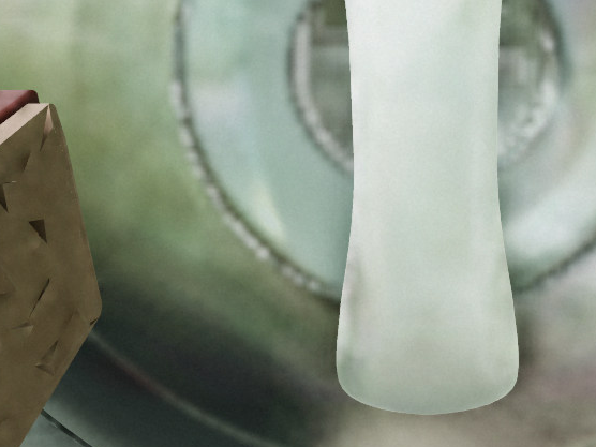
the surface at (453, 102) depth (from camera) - 11.5 centimetres.
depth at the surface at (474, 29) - 11.2 centimetres.
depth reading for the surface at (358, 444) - 18.2 centimetres.
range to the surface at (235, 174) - 16.0 centimetres.
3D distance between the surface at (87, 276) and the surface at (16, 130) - 1.7 centimetres.
